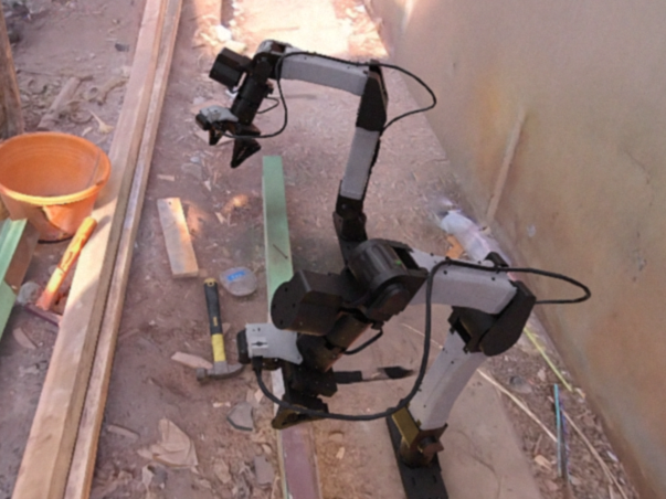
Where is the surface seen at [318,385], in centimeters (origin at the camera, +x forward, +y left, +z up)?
(76.3, 1.8, -17.3)

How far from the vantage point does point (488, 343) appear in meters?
0.86

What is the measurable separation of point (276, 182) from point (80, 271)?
0.55 m

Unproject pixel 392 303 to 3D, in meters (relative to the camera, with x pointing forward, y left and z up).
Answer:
(0.695, -0.069, -0.062)

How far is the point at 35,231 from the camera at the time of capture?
4.308 feet

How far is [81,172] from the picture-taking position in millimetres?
1469

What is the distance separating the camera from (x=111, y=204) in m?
1.37

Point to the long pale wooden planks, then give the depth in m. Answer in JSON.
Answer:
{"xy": [85, 381], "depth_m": 1.057}

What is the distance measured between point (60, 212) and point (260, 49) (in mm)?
564

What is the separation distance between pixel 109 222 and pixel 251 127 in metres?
0.38

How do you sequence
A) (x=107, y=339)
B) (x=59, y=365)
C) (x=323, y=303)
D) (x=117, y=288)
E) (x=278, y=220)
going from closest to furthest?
1. (x=323, y=303)
2. (x=59, y=365)
3. (x=107, y=339)
4. (x=117, y=288)
5. (x=278, y=220)

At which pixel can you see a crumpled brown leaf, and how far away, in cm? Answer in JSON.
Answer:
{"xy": [173, 452], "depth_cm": 105.6}

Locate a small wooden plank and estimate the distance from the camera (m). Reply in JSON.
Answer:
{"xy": [172, 212], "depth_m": 1.514}

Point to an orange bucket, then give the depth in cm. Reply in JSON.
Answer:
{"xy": [41, 160], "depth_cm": 144.4}

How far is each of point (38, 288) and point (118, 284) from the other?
162 mm

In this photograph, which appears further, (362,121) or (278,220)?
(278,220)

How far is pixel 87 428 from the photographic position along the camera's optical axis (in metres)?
1.00

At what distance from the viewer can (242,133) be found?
1319 millimetres

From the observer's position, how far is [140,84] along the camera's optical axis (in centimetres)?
179.2

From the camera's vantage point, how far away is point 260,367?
0.74 meters

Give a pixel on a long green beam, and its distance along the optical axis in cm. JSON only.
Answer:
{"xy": [272, 198], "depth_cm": 151.8}

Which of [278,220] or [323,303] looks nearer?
[323,303]
